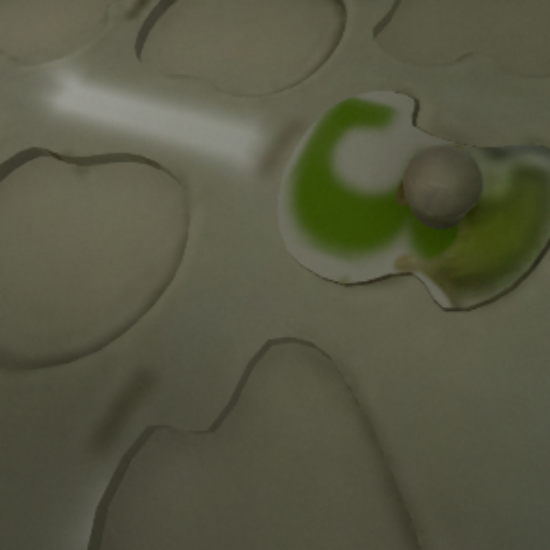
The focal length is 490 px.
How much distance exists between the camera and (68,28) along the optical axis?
11.6cm

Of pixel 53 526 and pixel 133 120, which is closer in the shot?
pixel 53 526

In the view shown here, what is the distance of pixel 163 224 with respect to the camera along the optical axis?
3.47 inches

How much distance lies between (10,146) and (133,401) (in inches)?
2.32

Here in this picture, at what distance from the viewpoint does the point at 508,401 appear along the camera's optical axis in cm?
6.4

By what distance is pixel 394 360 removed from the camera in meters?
0.068

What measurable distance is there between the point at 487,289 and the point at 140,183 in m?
0.063

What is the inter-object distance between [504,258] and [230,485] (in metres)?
0.048

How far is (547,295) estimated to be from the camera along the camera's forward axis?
6.7 centimetres

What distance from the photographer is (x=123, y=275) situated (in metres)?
0.086

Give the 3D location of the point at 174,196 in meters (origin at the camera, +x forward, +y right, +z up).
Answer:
(0.090, -0.018, 0.015)

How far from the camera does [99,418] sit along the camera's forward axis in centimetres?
7.5

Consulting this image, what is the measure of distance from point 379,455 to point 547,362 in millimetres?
25

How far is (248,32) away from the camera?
10.3 cm

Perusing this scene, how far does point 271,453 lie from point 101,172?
60 millimetres

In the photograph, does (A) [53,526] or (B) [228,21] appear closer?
(A) [53,526]

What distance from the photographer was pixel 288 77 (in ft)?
0.314

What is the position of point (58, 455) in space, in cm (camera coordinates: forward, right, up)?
(7.4, -2.7, -2.2)

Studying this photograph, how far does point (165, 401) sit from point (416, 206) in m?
0.044

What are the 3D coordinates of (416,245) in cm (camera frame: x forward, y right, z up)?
(7.3, 2.2, 0.5)
